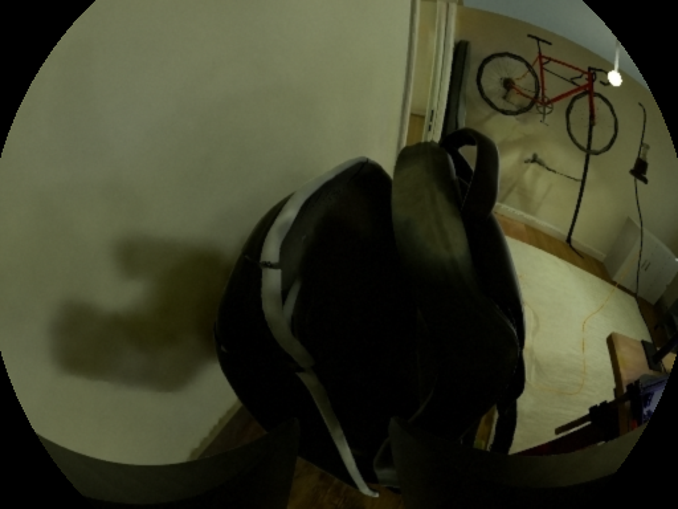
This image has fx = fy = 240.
Query: Which is nearer to the camera, would you say: pixel 273,290 or the black backpack near 342,243? Answer in a sentence.
Result: Looking at pixel 273,290 and the black backpack near 342,243, the camera sits closer to pixel 273,290.
Query: Depth estimate for pixel 143,427, please. Answer in a sentence.
Result: Pixel 143,427 appears at a camera distance of 17.3 centimetres.
Query: Which object, pixel 122,214 or pixel 240,61, has more distance to the camera? Answer in a sentence.
Result: From the camera's viewpoint, the farther of pixel 122,214 and pixel 240,61 is pixel 240,61.
Query: Estimate depth: pixel 276,149. Answer in a sentence.
Result: Looking through the camera, pixel 276,149 is about 26.3 centimetres away.
